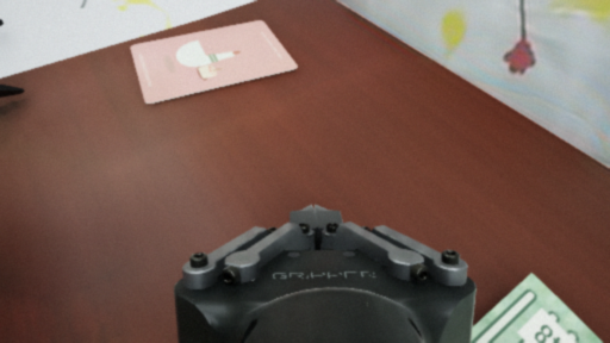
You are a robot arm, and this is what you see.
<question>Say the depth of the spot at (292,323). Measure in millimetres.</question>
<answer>82 millimetres.</answer>
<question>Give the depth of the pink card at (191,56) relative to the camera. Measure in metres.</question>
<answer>0.357 metres.</answer>
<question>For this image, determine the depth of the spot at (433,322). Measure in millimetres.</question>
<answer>106 millimetres.</answer>
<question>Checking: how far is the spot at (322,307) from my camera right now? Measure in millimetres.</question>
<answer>84 millimetres.</answer>
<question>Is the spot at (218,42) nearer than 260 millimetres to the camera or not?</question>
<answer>Nope.</answer>
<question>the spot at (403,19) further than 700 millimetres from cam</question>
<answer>Nope.</answer>
